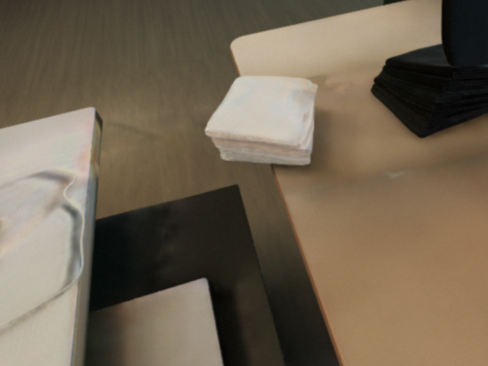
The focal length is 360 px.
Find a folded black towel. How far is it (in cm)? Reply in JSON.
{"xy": [477, 41], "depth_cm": 52.2}
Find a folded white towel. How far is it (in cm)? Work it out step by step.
Location: (277, 122)
Opposite edges: (220, 103), (312, 113)
Apparent size = √((312 - 220)² + (113 - 103)²) = 93 px
Real size ≈ 14.9 cm
Distance = focal length · real size / apparent size = 360 · 14.9 / 93 = 57.7 cm
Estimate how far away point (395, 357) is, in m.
0.436
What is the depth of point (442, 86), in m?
0.560
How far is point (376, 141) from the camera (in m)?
0.656
